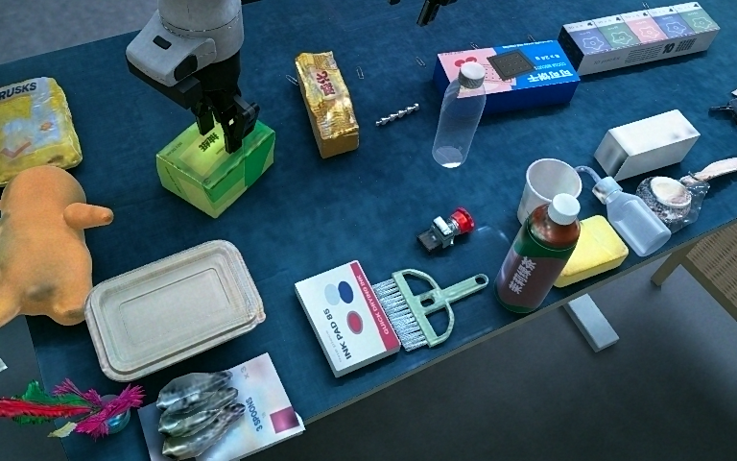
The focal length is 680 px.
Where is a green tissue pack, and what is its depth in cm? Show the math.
Position in the image: (209, 181)
Opposite edges: (188, 128), (248, 188)
Size in the image = sqrt((248 - 188)^2 + (188 - 128)^2) = 85 px
Actual size: about 11.4 cm
Depth = focal length * actual size / size in the image = 680 * 11.4 / 85 = 91.2 cm
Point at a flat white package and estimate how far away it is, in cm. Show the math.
Position in the image: (264, 418)
Opposite edges: (144, 436), (286, 396)
Size in the image = sqrt((286 - 144)^2 + (436 - 396)^2) = 148 px
Actual size: about 16.0 cm
Depth = focal length * actual size / size in the image = 680 * 16.0 / 148 = 73.5 cm
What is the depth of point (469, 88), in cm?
88.4
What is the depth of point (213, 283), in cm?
82.0
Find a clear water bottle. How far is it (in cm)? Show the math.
Position in the image: (458, 132)
Opposite edges: (439, 118), (475, 129)
Size in the image = sqrt((475 - 439)^2 + (129 - 118)^2) = 38 px
Actual size: about 5.2 cm
Depth = focal length * actual size / size in the image = 680 * 5.2 / 38 = 93.1 cm
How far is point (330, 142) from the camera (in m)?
0.973
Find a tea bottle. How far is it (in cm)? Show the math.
Position in the image: (513, 285)
Opposite edges: (510, 247), (560, 272)
Size in the image = sqrt((560 - 510)^2 + (272 - 247)^2) = 56 px
Actual size: about 6.5 cm
Depth = focal length * actual size / size in the image = 680 * 6.5 / 56 = 78.9 cm
